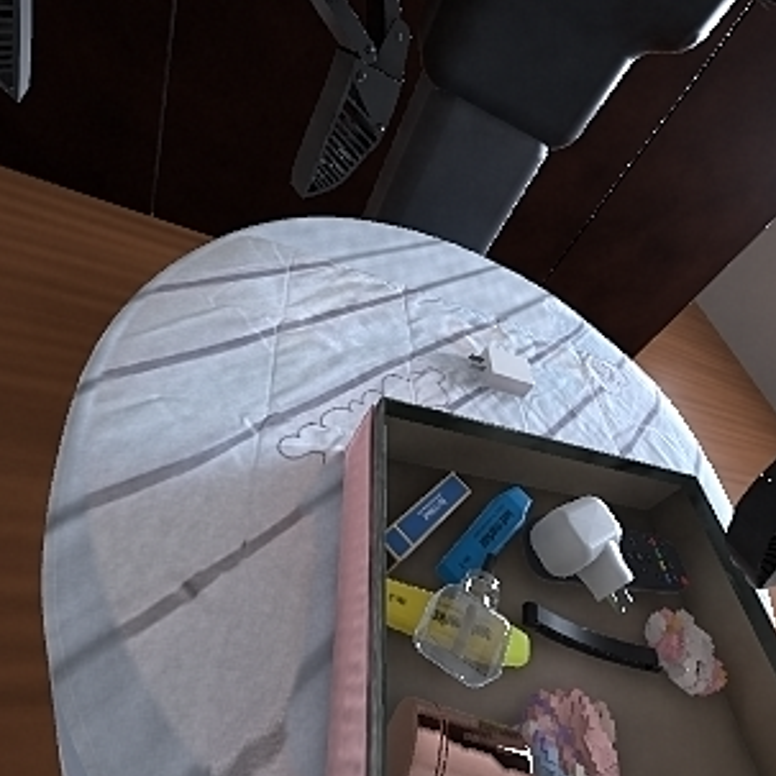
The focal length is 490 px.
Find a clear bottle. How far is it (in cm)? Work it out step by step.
Location: (480, 644)
Opposite edges: (443, 589), (506, 652)
Apparent size = √((506 − 443)² + (652 − 589)²) = 89 px
Physical size ≈ 4.4 cm
Depth = focal length × physical size / apparent size = 490 × 4.4 / 89 = 24.2 cm
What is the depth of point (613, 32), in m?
0.54
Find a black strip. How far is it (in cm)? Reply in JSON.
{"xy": [536, 623], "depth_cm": 29.6}
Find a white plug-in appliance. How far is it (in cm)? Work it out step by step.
Location: (590, 554)
Opposite edges: (556, 507), (624, 610)
Apparent size = √((624 − 556)² + (610 − 507)²) = 123 px
Physical size ≈ 7.4 cm
Depth = focal length × physical size / apparent size = 490 × 7.4 / 123 = 29.5 cm
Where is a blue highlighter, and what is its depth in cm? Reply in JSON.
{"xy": [475, 544], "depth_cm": 31.4}
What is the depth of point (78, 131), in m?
1.23
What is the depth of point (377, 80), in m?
0.21
